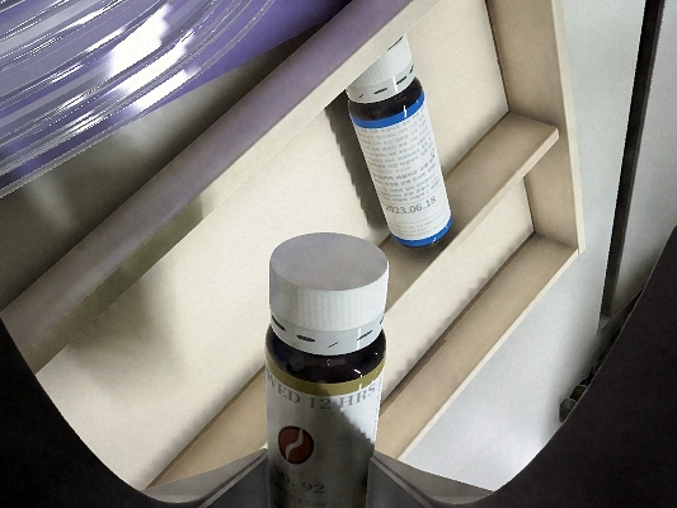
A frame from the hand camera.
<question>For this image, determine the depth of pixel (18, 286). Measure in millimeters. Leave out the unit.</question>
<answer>126</answer>
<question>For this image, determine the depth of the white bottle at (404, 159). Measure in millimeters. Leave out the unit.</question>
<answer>159</answer>
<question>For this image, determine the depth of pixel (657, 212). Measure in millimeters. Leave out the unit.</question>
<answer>404</answer>
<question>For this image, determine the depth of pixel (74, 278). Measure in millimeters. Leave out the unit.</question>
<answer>118</answer>
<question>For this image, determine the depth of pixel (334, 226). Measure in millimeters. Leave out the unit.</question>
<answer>185</answer>
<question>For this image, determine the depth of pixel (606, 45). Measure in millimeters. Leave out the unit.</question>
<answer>257</answer>
